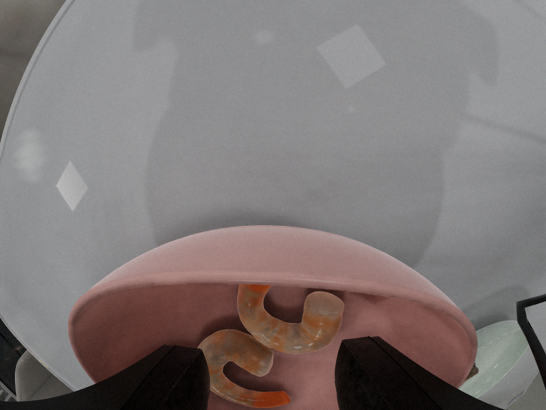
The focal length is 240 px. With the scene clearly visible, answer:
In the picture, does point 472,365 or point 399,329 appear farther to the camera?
point 399,329

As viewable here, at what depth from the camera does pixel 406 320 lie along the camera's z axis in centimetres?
7.3

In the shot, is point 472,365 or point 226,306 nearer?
point 472,365

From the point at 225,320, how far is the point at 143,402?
70 millimetres

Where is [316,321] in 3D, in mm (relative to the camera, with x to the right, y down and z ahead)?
(17, 44, 82)

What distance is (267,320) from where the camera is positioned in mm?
89

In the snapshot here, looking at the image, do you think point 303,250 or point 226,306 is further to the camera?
point 226,306

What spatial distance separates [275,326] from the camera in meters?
0.090

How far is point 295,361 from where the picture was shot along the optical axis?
0.108 meters

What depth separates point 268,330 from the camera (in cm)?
8.9

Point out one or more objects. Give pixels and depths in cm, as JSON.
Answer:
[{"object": "shrimp", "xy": [227, 344], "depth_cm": 9.2}]

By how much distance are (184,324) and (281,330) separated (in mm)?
45

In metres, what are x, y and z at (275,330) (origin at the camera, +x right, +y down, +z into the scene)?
(0.001, 0.051, 0.090)

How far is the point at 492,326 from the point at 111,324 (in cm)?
22.3

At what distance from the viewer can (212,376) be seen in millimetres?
90

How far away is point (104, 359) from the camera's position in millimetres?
61

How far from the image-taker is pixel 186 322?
0.317ft

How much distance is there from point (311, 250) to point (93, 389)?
0.058m
